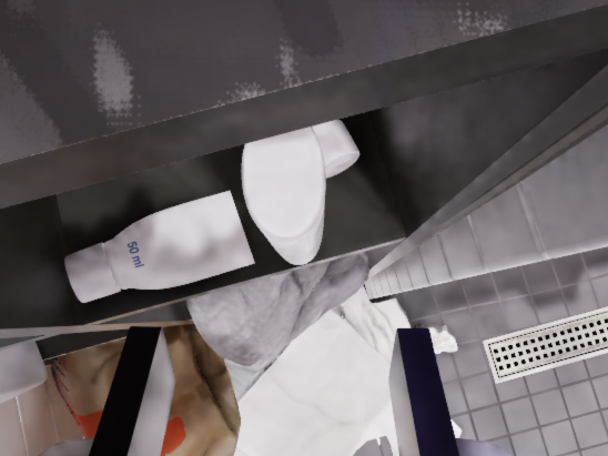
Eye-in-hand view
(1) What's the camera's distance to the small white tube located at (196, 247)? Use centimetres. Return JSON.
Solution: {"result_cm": 30.7}
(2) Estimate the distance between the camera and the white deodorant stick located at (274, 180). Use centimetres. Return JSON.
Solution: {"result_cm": 20.2}
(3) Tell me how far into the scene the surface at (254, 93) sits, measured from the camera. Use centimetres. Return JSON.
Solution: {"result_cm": 6.4}
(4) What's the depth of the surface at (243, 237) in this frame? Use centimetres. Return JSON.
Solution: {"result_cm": 31.5}
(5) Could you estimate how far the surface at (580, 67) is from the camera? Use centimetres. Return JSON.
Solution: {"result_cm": 10.4}
